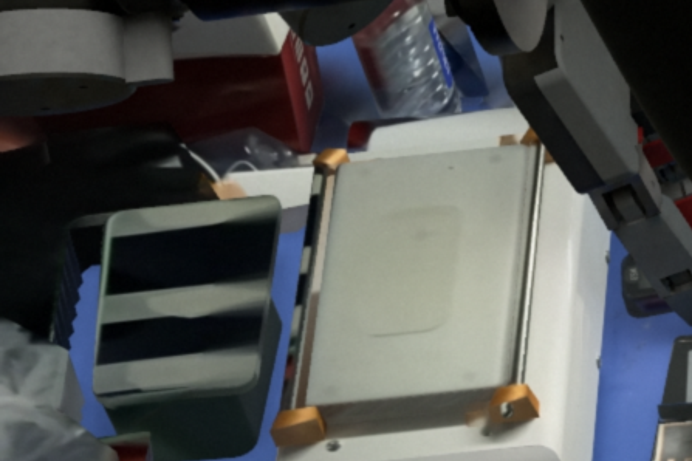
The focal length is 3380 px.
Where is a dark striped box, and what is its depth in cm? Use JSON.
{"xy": [198, 331], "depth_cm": 230.0}
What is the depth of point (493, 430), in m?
2.119
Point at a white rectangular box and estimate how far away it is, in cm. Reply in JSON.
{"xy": [486, 372], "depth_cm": 213.1}
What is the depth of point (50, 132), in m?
2.543
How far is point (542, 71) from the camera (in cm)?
208.8
